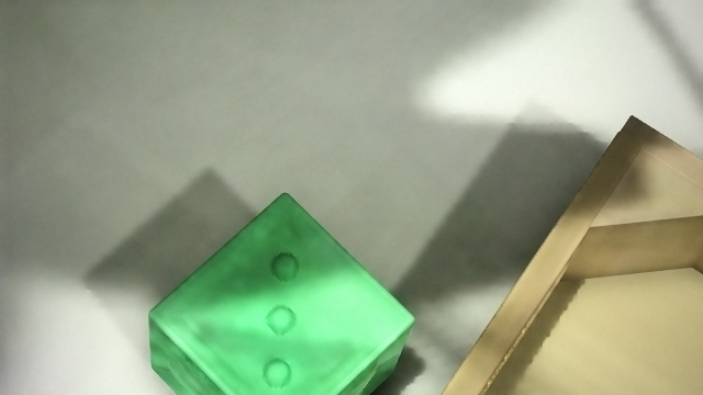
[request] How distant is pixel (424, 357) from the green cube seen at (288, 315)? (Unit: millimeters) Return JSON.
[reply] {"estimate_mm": 71}
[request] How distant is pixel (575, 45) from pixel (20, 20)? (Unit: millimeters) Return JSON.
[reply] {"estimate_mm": 186}
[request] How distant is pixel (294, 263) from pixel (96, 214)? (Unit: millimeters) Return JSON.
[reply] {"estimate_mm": 88}
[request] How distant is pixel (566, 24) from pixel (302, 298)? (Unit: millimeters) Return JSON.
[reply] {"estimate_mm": 159}
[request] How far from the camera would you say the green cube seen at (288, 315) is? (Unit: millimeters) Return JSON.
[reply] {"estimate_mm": 460}
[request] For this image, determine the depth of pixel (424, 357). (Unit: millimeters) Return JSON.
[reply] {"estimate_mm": 516}
